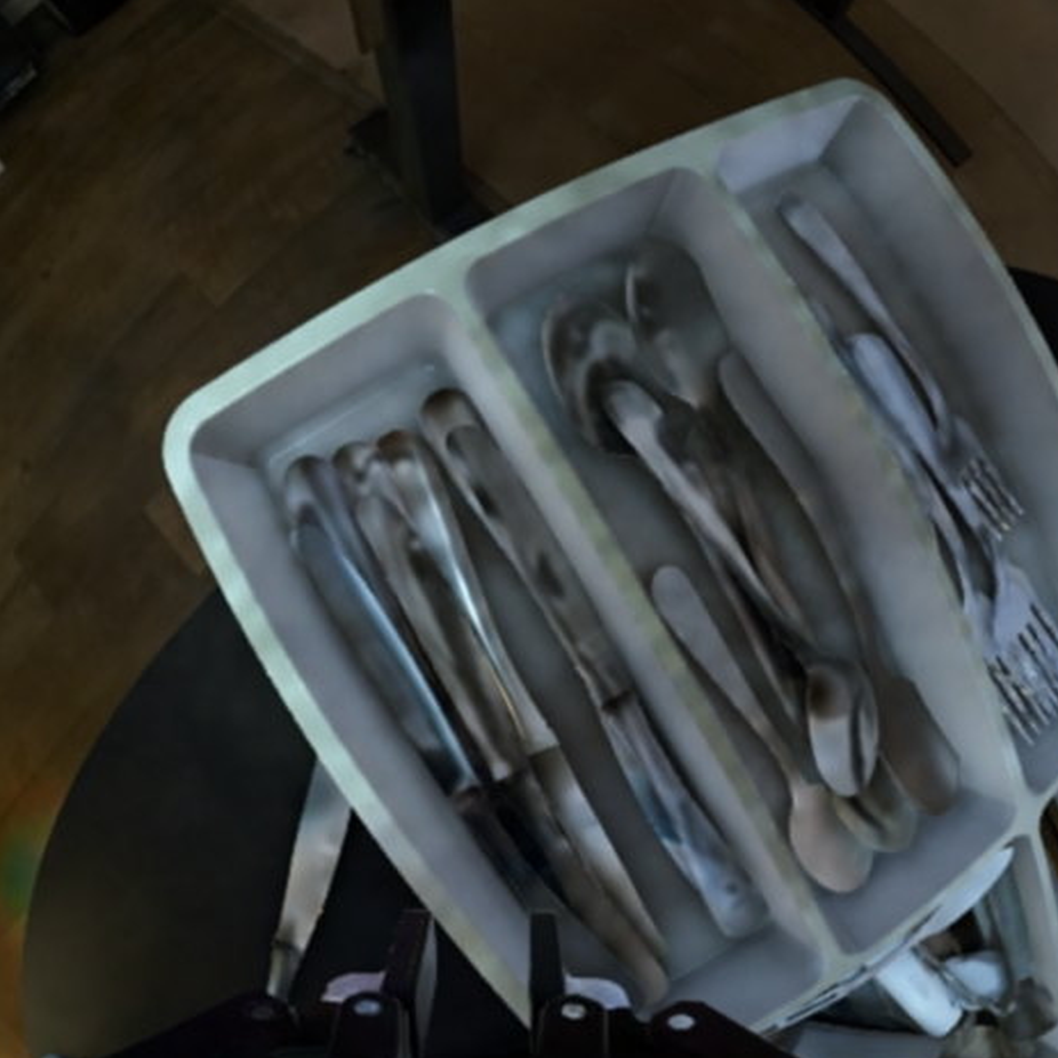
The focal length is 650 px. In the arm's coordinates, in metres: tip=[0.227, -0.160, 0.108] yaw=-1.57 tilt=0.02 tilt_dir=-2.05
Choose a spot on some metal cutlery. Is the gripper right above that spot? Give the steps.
Metal cutlery: at (837, 254)
Where the gripper would land: (483, 841)
Error right in the picture: about 0.139 m
Error up in the picture: about 0.212 m
Picture right, in the arm's axes = (cos(yaw), sin(yaw)) = (cos(-1.57), sin(-1.57)) = (0.001, -1.000)
Picture up, in the arm's axes = (-sin(yaw), cos(yaw)) = (1.000, 0.001)
Move = error right * picture right + error up * picture up = 0.139 * (0.001, -1.000) + 0.212 * (1.000, 0.001) = (0.212, -0.139) m
New position = tip + move = (0.227, -0.160) + (0.212, -0.139) = (0.439, -0.299) m
Distance to move = sqrt(0.212^2 + (-0.139)^2) = 0.254 m
Lined up (within 0.02 m)? 0.254 >= 0.02, so no
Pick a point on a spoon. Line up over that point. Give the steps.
Spoon: at (837, 736)
Where the gripper would land: (483, 841)
Error right in the picture: about 0.117 m
Error up in the picture: about 0.034 m
Picture right, in the arm's axes = (cos(yaw), sin(yaw)) = (cos(-1.57), sin(-1.57)) = (0.001, -1.000)
Picture up, in the arm's axes = (-sin(yaw), cos(yaw)) = (1.000, 0.001)
Move = error right * picture right + error up * picture up = 0.117 * (0.001, -1.000) + 0.034 * (1.000, 0.001) = (0.034, -0.117) m
New position = tip + move = (0.227, -0.160) + (0.034, -0.117) = (0.261, -0.277) m
Distance to move = sqrt(0.034^2 + (-0.117)^2) = 0.122 m
Lined up before moving (within 0.02 m)? 0.122 >= 0.02, so no
